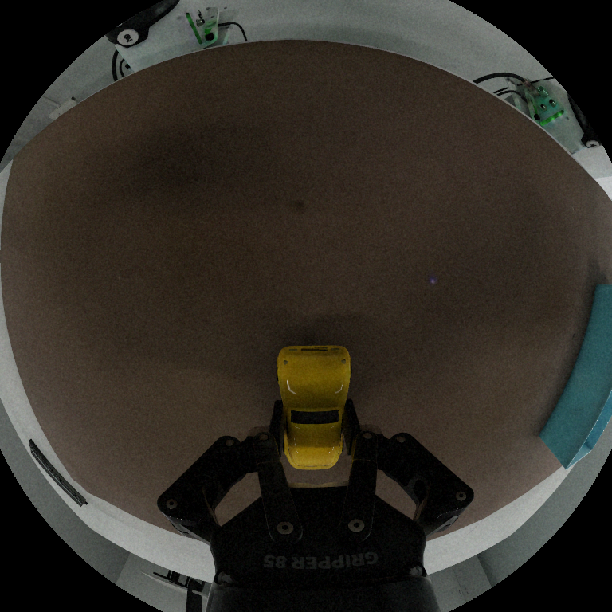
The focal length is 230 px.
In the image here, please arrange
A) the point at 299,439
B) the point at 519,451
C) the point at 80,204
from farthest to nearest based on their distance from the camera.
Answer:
the point at 519,451, the point at 80,204, the point at 299,439

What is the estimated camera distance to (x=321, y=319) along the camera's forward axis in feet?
0.579

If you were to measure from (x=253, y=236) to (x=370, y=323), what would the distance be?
111mm

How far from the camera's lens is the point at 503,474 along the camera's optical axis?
244 millimetres

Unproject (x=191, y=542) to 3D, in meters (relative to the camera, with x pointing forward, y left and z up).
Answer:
(0.283, 0.260, -0.537)

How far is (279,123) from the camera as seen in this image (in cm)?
14.5

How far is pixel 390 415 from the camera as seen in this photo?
0.197m

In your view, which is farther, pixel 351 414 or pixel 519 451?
pixel 519 451

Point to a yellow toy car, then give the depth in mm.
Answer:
(321, 409), 130 mm

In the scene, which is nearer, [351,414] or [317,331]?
[351,414]

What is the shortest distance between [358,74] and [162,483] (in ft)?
1.789

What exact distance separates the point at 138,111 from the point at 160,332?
23.0 centimetres

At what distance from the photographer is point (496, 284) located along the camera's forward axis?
172mm

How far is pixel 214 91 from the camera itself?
13.4 cm

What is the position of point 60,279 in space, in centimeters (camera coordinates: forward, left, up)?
(16.5, 29.5, 3.2)

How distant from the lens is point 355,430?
118 millimetres

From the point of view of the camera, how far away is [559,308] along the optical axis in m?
0.178
